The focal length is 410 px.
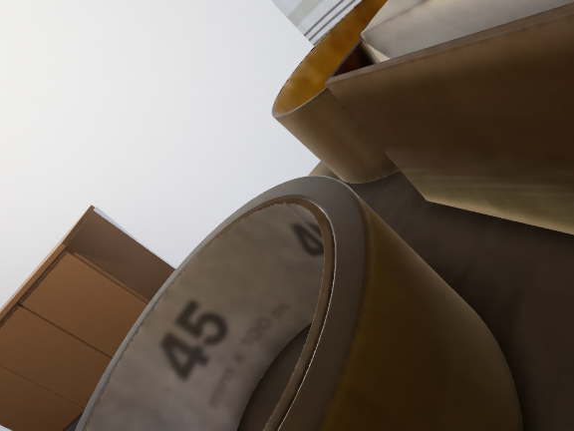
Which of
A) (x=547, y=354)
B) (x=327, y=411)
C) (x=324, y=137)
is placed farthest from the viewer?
(x=324, y=137)

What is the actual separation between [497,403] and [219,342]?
82 millimetres

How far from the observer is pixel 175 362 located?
4.77 inches

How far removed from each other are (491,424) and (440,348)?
15 mm

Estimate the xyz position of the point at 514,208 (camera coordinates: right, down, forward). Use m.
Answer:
(0.053, -0.002, 0.097)

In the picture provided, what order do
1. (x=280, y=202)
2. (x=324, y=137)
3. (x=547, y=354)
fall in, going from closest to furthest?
(x=547, y=354), (x=280, y=202), (x=324, y=137)

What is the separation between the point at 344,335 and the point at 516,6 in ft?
0.23

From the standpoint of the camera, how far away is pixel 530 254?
9.4 cm

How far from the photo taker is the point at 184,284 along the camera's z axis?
0.401 ft

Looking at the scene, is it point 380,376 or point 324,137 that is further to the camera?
point 324,137

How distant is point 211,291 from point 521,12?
102 millimetres

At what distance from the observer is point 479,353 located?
0.239ft

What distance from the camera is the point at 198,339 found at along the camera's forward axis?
126mm

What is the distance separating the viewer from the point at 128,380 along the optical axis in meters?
0.11

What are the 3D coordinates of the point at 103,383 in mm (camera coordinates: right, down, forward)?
(-50, 46, 109)

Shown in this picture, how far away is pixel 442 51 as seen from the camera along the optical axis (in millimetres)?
72

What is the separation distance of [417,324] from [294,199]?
0.04 metres

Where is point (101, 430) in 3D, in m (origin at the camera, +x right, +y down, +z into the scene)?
(-0.046, 0.053, 0.099)

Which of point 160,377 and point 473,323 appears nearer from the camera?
point 473,323

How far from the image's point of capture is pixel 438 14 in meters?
0.09

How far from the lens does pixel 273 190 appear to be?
10.9 cm

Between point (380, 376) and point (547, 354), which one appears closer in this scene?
point (380, 376)
